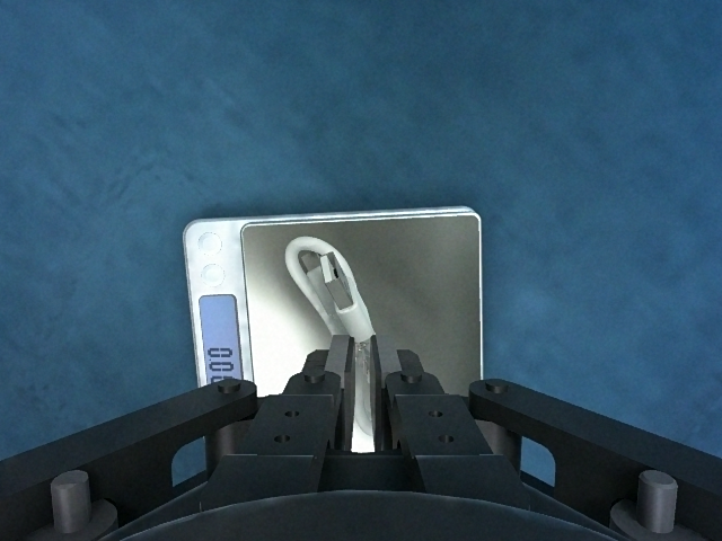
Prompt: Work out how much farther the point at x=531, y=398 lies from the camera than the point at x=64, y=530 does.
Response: 31 millimeters

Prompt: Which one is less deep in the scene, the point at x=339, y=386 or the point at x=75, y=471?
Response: the point at x=75, y=471

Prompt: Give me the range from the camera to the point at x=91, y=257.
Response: 225 millimeters

